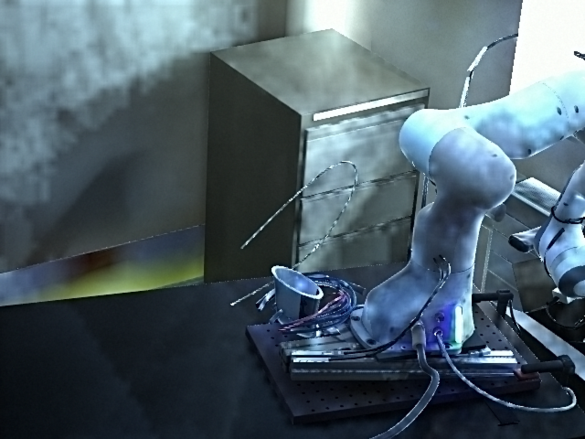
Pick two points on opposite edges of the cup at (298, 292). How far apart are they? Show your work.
True size: about 9.3 cm
Edges: (296, 271), (301, 319)
Size in the image = sqrt((301 - 296)^2 + (319 - 271)^2) = 48 px
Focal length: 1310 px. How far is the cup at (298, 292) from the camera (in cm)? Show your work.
Depth = focal length * true size / size in the image = 1310 * 9.3 / 48 = 253.8 cm
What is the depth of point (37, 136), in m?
3.556
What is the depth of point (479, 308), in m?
2.499
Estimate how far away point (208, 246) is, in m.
3.961
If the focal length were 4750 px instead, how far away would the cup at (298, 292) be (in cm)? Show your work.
Depth = focal length * true size / size in the image = 4750 * 9.3 / 48 = 920.3 cm
